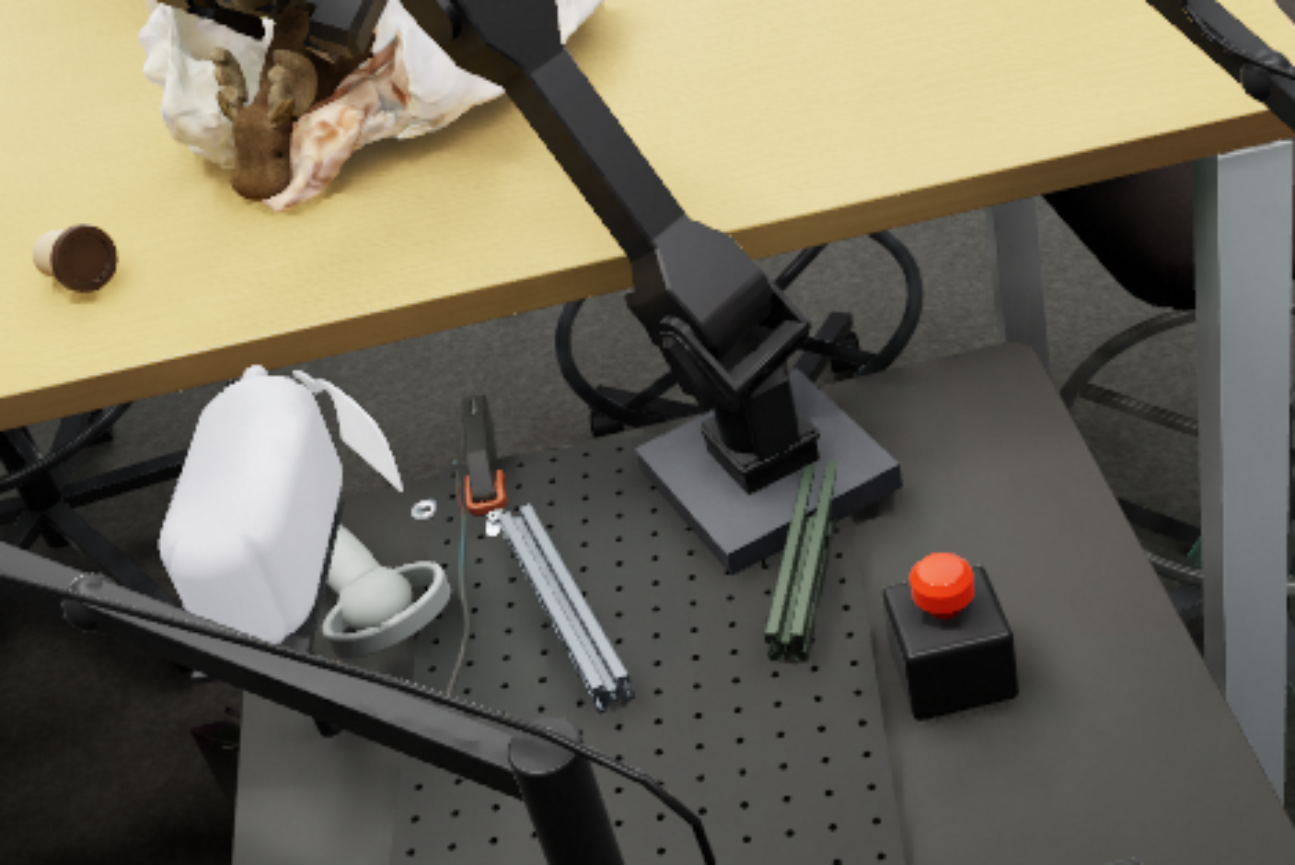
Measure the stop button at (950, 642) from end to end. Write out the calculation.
Actual size ≈ 10.2 cm
Opposite edges: (929, 555), (968, 710)
Size in the image = √((968 − 929)² + (710 − 555)²) = 160 px
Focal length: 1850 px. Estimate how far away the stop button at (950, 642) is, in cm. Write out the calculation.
Distance from the camera = focal length × actual size / size in the image = 1850 × 10.2 / 160 = 117.9 cm
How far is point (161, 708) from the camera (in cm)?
250.4
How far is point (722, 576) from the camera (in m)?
1.260
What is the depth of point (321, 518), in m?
1.145
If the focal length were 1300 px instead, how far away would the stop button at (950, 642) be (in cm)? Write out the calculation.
Distance from the camera = focal length × actual size / size in the image = 1300 × 10.2 / 160 = 82.9 cm
